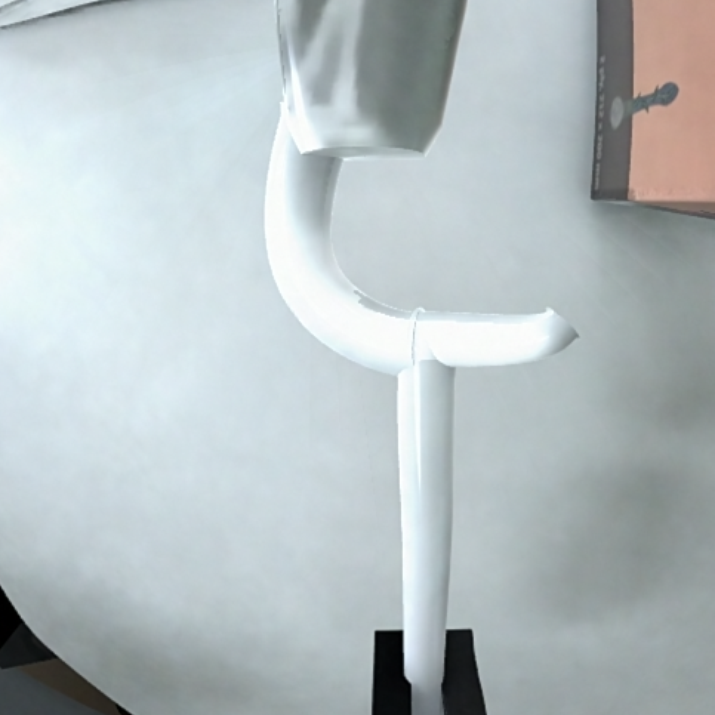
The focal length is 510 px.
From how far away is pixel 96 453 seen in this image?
0.755 ft

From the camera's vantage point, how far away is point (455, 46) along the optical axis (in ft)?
0.20

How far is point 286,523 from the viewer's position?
23.3cm

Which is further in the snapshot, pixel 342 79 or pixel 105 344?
pixel 105 344

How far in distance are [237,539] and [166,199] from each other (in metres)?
0.16

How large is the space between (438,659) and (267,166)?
0.17 meters

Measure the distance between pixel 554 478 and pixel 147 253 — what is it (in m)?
0.21

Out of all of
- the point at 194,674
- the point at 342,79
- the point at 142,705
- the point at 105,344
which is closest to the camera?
the point at 342,79

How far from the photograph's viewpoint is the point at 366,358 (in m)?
0.07

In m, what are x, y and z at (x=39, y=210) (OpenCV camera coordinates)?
(-0.149, -0.063, 0.196)

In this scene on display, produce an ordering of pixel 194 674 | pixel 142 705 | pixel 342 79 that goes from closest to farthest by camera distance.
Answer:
1. pixel 342 79
2. pixel 194 674
3. pixel 142 705

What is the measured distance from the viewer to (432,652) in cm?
7.8

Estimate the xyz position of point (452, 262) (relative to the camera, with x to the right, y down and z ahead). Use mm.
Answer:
(37, -37, 193)

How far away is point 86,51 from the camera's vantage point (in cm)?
17.4

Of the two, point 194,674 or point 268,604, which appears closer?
point 268,604

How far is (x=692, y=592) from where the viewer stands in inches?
9.46

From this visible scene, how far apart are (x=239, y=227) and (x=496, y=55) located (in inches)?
4.87

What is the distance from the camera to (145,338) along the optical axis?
8.28 inches

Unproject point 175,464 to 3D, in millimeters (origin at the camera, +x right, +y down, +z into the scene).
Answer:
(-86, 51, 228)

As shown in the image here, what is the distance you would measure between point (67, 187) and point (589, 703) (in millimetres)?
436

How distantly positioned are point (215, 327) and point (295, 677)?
0.717 feet

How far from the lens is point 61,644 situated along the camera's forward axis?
0.931 feet
